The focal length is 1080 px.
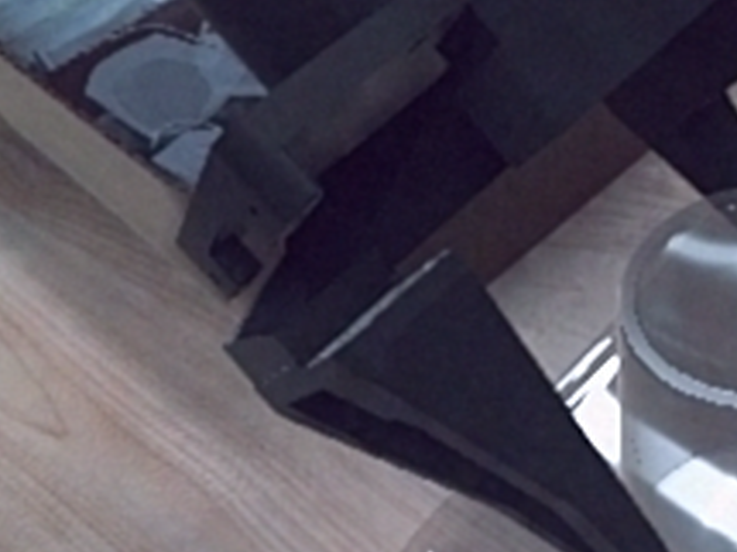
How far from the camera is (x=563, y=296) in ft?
0.988

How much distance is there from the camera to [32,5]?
37.8 cm

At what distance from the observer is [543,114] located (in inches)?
5.95

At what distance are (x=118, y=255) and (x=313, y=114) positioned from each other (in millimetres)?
241

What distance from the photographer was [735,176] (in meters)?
0.209

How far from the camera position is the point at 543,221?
1.021ft

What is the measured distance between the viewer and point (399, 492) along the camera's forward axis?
10.75 inches

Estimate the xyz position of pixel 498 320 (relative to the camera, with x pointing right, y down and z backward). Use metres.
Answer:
(0.018, 0.006, -0.143)

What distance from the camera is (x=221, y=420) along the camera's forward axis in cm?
30.8

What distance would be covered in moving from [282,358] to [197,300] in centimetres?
18.6

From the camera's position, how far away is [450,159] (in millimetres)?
196

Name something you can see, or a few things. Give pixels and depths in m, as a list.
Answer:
- mesh tea bag (169, 84): 0.328 m

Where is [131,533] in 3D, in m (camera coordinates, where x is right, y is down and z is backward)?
(-0.060, 0.068, -0.291)

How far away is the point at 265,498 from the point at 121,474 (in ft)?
0.148

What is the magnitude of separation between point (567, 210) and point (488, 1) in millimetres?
173
